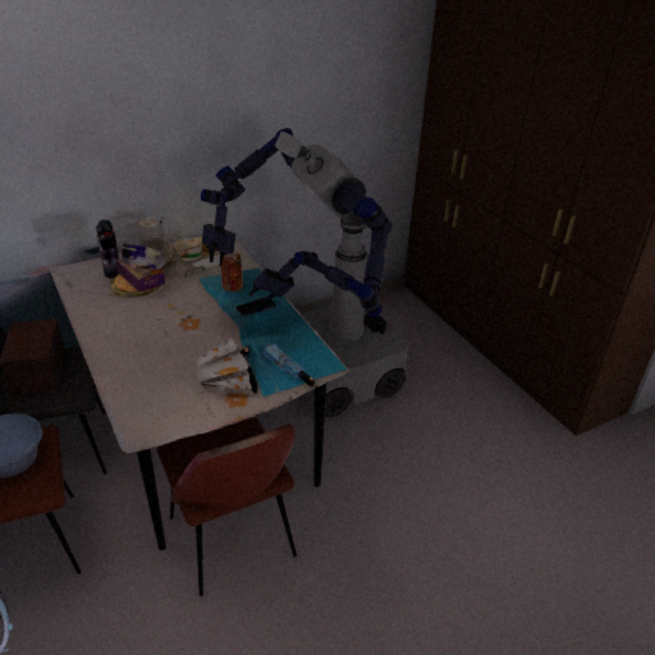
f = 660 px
1. What's the distance to the purple box at (123,269) from the camera position?
Its depth is about 10.2 ft.
2. The white bowl at (187,246) — depth?
Close to 11.2 ft.
3. Report the depth value at the brown upholstered chair at (219,490).
About 7.8 ft.
